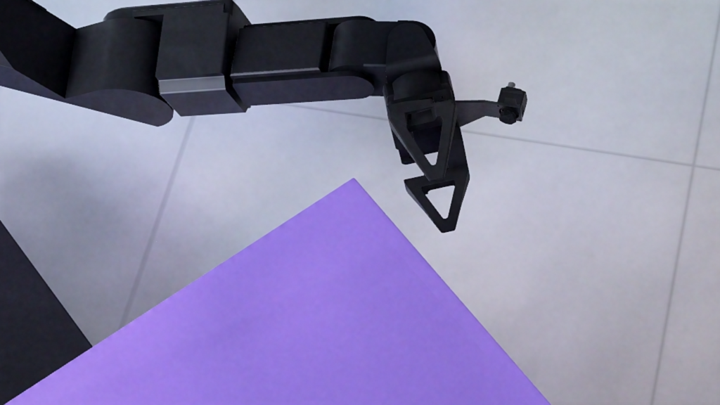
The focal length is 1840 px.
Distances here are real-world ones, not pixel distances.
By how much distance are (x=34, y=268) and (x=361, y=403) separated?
3.669 ft

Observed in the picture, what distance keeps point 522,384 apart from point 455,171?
0.349 metres

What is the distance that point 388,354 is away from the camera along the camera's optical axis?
1.631m

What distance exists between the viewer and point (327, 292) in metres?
1.670

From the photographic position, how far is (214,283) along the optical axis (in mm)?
1686

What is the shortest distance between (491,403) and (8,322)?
1156mm

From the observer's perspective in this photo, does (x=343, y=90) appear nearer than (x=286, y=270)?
No

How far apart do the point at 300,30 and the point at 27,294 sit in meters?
0.850

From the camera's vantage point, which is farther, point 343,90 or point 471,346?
point 343,90

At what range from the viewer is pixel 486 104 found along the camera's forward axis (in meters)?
1.855

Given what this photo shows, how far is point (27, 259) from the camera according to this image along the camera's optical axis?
2630mm

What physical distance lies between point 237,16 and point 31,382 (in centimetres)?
78.9

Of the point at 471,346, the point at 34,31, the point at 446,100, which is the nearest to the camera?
the point at 471,346

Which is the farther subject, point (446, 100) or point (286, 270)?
point (446, 100)

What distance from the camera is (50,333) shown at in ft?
8.411

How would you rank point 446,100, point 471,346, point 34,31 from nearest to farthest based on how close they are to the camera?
1. point 471,346
2. point 446,100
3. point 34,31

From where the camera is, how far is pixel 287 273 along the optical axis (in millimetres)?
1684

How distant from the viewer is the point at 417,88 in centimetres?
185.4

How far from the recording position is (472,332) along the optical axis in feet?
5.364

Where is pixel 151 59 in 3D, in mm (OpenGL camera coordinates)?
(-223, 153, -1961)

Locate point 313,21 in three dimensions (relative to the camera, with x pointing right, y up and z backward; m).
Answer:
(-0.049, 0.191, -1.934)

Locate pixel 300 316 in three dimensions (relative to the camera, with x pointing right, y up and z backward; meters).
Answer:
(-0.054, -0.103, -1.660)

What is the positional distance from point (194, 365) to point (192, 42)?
1.421 ft
